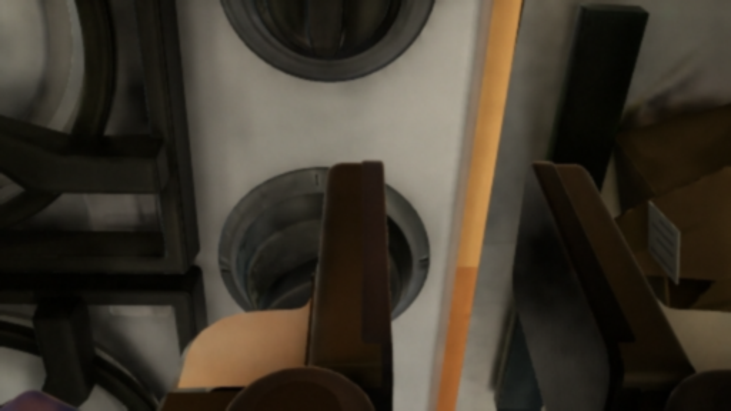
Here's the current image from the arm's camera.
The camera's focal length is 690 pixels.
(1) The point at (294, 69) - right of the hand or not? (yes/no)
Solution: no
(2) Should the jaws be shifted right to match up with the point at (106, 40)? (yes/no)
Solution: no
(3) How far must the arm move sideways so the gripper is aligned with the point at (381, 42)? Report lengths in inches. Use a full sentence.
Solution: I need to move sideways to line up with the point at (381, 42), and the move is 0.3 inches to the left.
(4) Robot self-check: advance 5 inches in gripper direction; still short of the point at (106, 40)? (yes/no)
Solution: no
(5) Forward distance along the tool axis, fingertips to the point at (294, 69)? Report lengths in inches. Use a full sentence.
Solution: Projected onto the approach axis, the distance from the fingertips to the point at (294, 69) comes to 3.2 inches.
